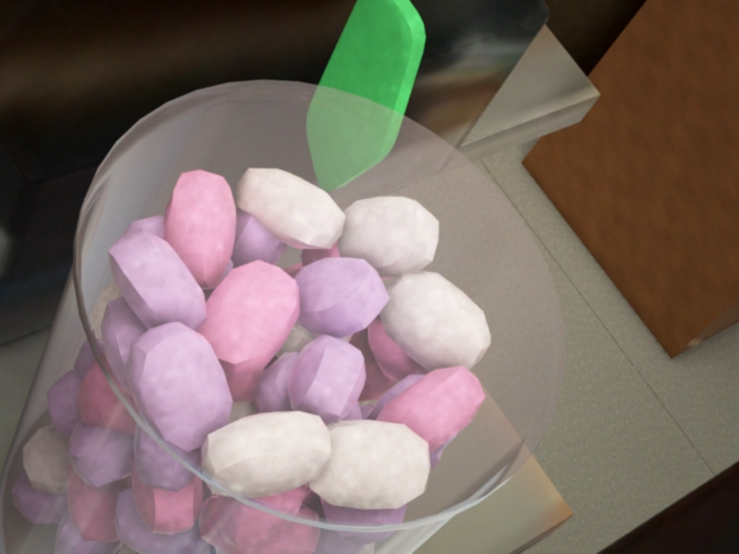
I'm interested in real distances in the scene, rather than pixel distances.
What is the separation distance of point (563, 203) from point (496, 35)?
4.162 ft

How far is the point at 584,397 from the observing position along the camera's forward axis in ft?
5.083

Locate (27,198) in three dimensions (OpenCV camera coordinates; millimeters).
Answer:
(-79, -18, 337)

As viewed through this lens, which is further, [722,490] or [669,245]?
[669,245]

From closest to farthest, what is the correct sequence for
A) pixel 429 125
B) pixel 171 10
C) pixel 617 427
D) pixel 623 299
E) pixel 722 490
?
pixel 171 10 < pixel 429 125 < pixel 722 490 < pixel 617 427 < pixel 623 299

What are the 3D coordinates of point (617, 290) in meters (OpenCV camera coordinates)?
(0.281, 0.015, 1.653)

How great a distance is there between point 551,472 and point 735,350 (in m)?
0.324

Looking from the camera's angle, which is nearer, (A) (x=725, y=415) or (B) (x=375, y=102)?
(B) (x=375, y=102)

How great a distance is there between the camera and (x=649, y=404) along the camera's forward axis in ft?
5.180

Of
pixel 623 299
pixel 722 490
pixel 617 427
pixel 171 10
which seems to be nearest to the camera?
pixel 171 10

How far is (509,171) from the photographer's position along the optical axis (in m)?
1.692

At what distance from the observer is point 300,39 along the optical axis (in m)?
0.386

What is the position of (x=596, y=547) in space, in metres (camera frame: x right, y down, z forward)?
(0.225, 0.269, 1.451)

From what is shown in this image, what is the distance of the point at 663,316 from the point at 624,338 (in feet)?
0.162

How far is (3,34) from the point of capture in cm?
34.9

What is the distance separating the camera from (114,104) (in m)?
0.350

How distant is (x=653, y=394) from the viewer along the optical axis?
1.590m

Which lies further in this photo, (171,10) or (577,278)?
(577,278)

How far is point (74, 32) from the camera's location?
35.8 cm

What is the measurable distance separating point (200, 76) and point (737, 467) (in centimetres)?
25.0

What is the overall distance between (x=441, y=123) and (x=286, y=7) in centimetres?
8.0

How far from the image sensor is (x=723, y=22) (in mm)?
1427
